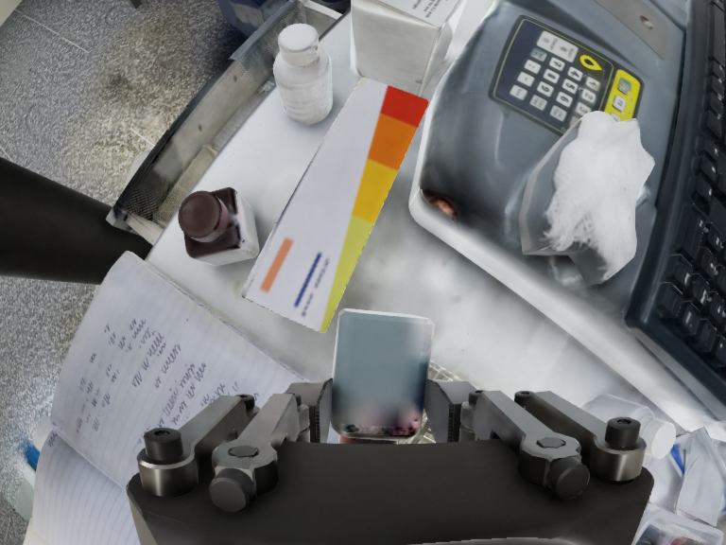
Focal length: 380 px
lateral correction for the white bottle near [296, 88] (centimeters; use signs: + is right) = -5
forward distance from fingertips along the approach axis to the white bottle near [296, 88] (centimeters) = 5
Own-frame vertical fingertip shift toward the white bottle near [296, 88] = up
